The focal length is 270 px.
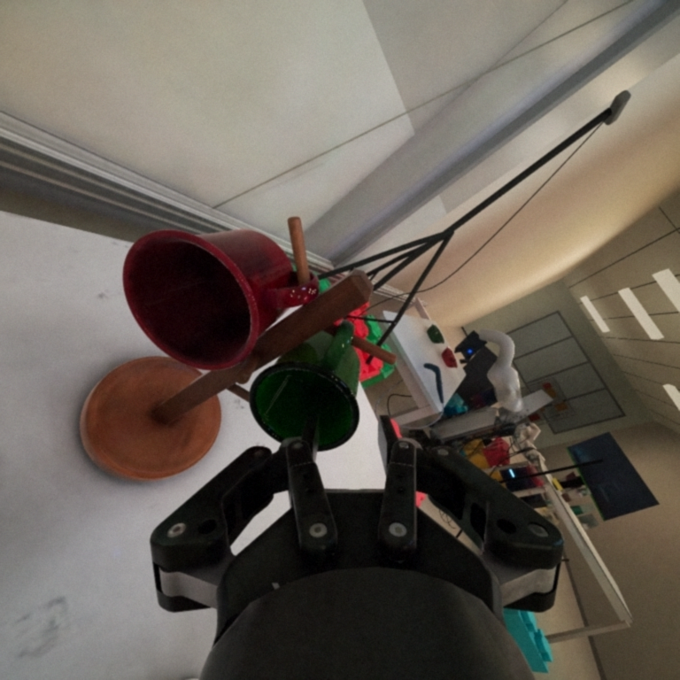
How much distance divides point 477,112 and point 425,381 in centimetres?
103.3

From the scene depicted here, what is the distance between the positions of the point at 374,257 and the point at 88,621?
0.848 metres

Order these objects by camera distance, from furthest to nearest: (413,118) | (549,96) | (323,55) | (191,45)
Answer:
1. (549,96)
2. (413,118)
3. (323,55)
4. (191,45)

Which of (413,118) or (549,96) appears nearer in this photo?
(413,118)

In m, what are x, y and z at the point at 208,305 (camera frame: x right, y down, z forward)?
(-0.124, -0.033, 0.257)

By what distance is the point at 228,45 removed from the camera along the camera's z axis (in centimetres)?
42.8

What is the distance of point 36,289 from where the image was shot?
0.997 feet

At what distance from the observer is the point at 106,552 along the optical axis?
255 millimetres

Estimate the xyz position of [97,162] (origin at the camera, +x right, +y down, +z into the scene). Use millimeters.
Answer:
(-428, -313, 480)

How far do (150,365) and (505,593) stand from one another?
1.269 ft

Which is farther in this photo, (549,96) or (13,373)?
(549,96)

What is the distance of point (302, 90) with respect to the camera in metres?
0.531

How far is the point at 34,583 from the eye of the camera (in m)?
0.217

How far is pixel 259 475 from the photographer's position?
0.132 m

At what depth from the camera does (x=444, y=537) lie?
0.300 feet

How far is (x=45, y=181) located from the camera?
1.452 ft

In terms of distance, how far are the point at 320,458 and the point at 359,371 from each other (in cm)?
34.6
